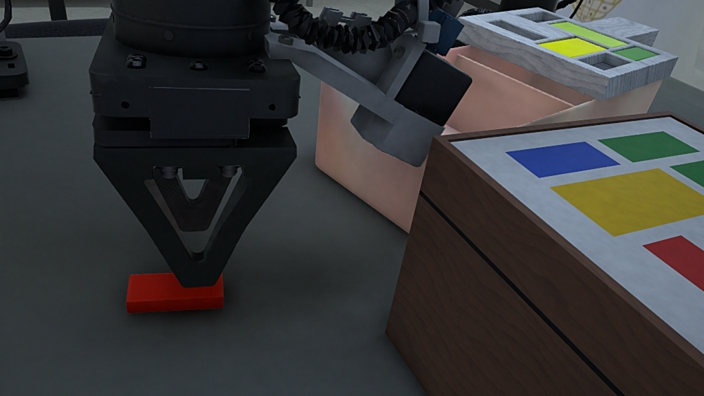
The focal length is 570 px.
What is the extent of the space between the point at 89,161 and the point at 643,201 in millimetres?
314

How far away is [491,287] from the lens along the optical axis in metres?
0.20

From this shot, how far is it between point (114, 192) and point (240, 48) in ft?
0.58

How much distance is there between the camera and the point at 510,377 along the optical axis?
196 mm

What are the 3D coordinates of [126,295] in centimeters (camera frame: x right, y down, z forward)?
(-10.7, 4.6, 27.1)

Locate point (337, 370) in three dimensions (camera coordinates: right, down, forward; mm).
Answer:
(-7, 76, 252)

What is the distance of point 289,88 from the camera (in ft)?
0.61

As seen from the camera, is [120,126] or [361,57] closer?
[120,126]

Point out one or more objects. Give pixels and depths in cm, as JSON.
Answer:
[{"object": "slotted board", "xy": [505, 37], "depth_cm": 43.0}]

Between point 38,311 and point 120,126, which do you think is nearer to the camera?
point 120,126

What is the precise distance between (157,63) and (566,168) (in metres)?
0.15

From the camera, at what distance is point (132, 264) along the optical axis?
0.29m

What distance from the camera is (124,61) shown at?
184 millimetres

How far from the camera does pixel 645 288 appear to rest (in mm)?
158

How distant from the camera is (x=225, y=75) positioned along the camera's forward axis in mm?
183

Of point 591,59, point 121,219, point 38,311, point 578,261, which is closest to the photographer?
point 578,261

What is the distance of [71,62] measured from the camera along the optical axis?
1.588 feet
